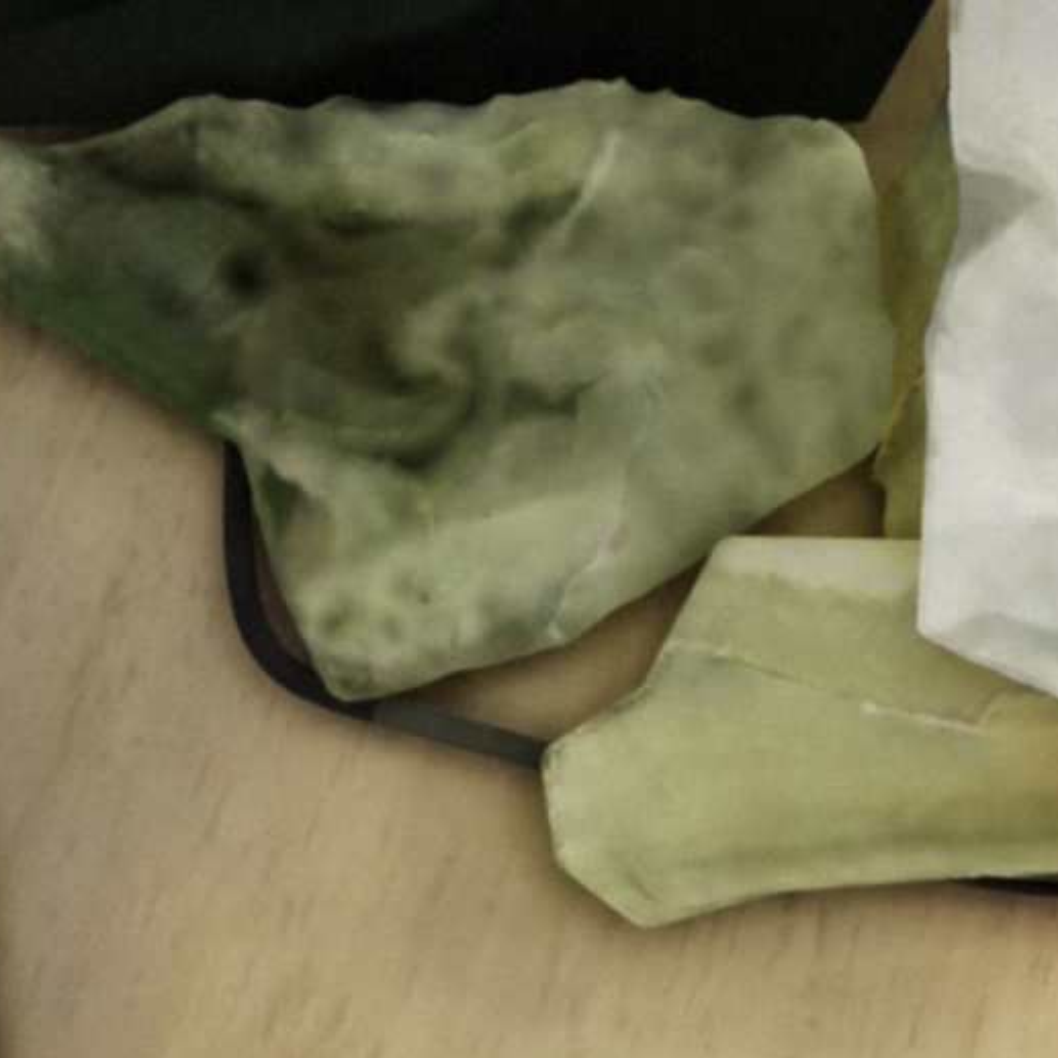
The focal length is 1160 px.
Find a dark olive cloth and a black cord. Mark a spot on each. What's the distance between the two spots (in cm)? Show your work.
Dark olive cloth: pixel (649, 322), depth ~ 21.7 cm
Black cord: pixel (238, 539), depth ~ 24.4 cm
Difference across the image ~ 9.0 cm
Depth difference = 24.4 - 21.7 = 2.7 cm
Distance = sqrt(difference across the image**2 + depth difference**2) = sqrt(9.0**2 + 2.7**2) = 9.4 cm
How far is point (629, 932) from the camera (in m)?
0.226
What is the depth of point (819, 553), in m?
0.219
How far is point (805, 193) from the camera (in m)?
0.228
